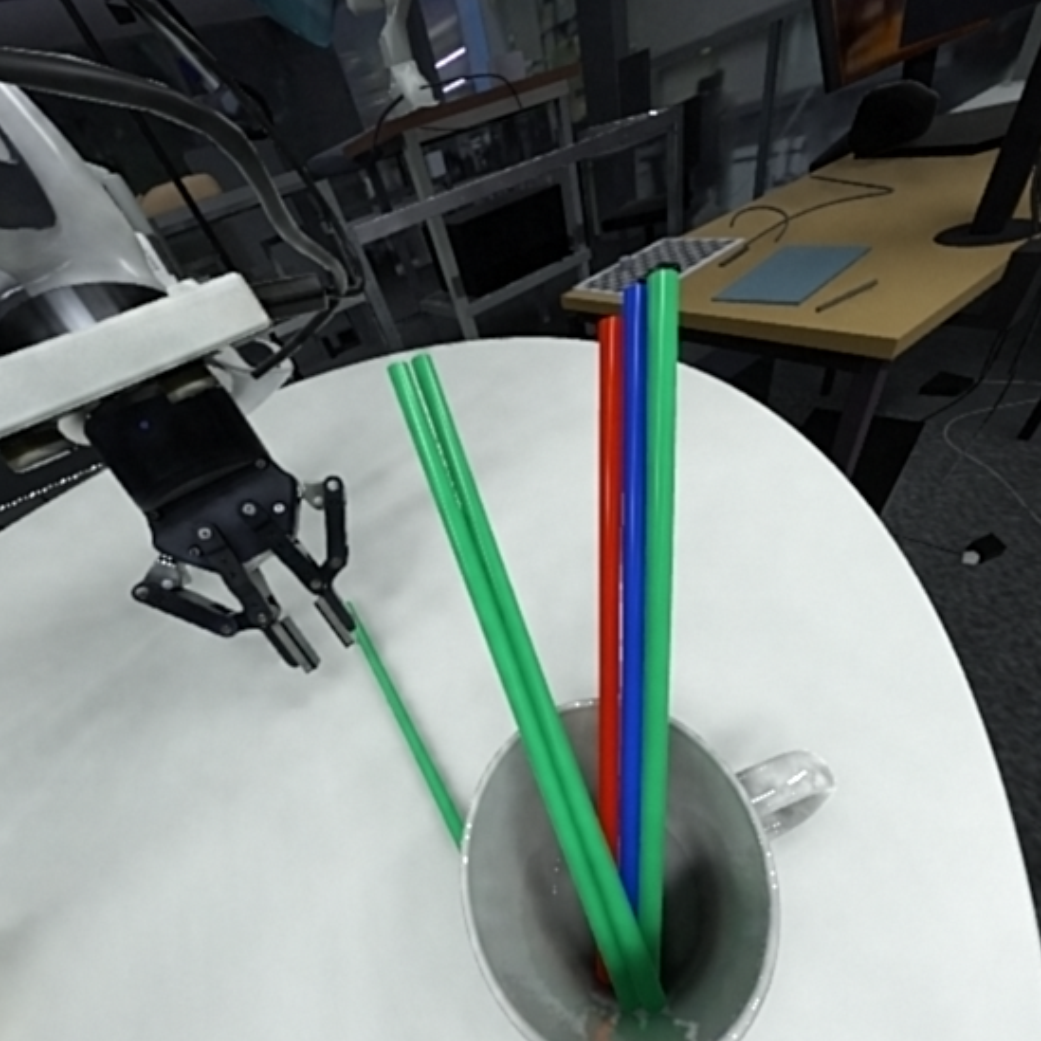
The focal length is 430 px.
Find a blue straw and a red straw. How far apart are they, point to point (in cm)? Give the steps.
Blue straw: at (634, 294), depth ≈ 13.0 cm
Red straw: at (607, 461), depth ≈ 14.0 cm
Difference in the image plane ≈ 4.9 cm
Depth difference = 14.0 - 13.0 = 1.0 cm
Distance = sqrt(difference in the image plane^2 + depth difference^2) = sqrt(4.9^2 + 1.0^2) = 5.0 cm
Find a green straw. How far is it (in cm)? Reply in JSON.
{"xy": [433, 782], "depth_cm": 24.2}
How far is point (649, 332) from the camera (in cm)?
12.7
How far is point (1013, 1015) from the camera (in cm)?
14.7
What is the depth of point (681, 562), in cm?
31.8
